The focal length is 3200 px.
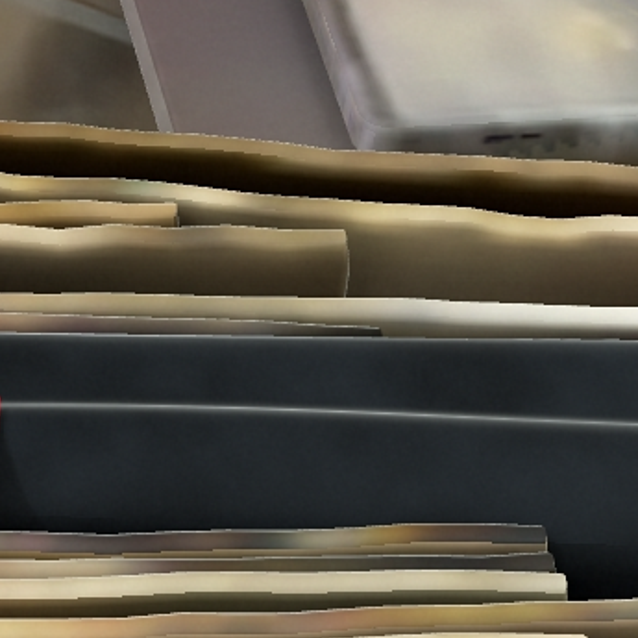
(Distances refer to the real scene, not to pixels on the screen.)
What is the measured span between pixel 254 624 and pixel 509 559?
31 millimetres

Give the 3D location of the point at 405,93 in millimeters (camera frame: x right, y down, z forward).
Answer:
(13, -33, 466)

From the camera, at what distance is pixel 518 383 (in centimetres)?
37.0

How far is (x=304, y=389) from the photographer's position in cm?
36.5

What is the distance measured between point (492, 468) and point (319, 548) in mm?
23

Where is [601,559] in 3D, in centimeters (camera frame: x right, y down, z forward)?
(3.1, 2.6, 35.3)

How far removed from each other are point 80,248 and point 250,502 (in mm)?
50

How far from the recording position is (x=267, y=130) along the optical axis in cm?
46.6

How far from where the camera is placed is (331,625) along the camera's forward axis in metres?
0.34

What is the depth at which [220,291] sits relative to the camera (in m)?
0.39

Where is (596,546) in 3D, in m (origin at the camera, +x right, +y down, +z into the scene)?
(0.031, 0.025, 0.353)

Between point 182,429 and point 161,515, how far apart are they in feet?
0.04

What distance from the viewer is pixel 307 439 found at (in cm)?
35.4

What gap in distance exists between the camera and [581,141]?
0.47 metres

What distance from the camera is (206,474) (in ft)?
1.15

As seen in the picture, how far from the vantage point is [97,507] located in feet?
1.14

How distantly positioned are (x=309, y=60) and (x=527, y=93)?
3.4cm

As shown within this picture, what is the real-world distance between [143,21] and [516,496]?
15.2 cm
